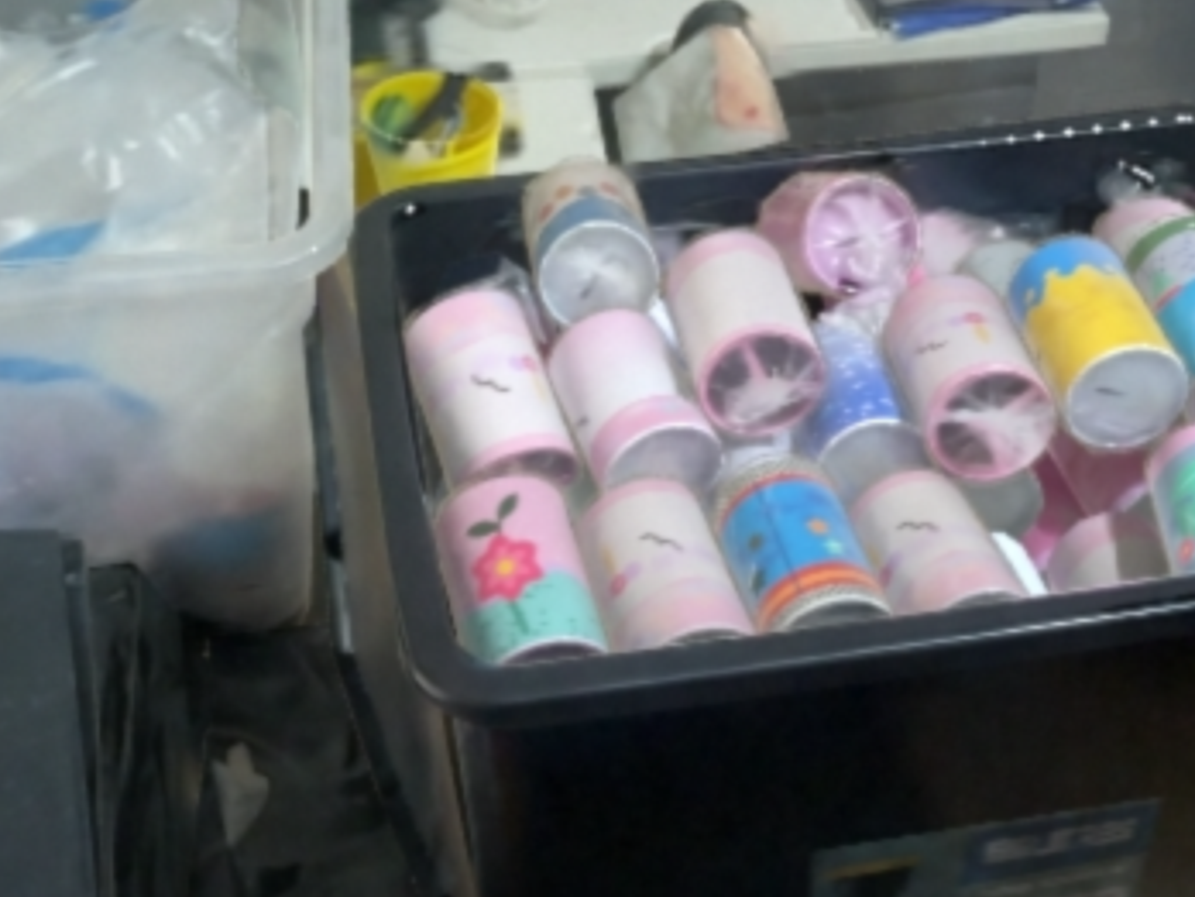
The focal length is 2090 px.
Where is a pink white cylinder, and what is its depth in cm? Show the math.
Location: (503, 400)
Edge pixels: (419, 402), (545, 366)
Apparent span = √((545 - 419)² + (402 - 366)²) = 131 px
True span ≈ 7.1 cm
Distance from the camera = focal length × true span / apparent span = 2090 × 7.1 / 131 = 113.3 cm
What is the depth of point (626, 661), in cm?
95.5
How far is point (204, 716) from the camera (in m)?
1.38
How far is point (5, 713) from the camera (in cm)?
118.3
